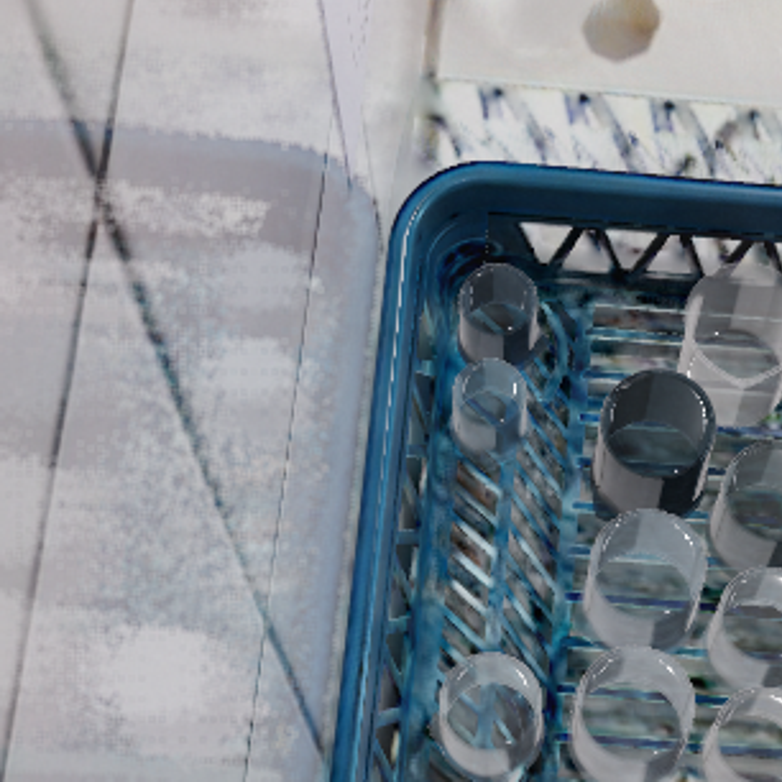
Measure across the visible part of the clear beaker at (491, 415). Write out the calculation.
True size: about 3.1 cm
Opposite edges: (452, 415), (529, 415)
Size in the image = 529 - 452 = 77 px
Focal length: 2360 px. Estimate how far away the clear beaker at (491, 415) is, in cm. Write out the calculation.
Distance = focal length * true size / size in the image = 2360 * 3.1 / 77 = 95.0 cm
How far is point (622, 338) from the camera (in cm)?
101.0
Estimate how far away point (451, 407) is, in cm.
99.5
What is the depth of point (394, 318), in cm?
93.0
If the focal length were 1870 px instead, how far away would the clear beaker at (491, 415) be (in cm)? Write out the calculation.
Distance = focal length * true size / size in the image = 1870 * 3.1 / 77 = 75.3 cm
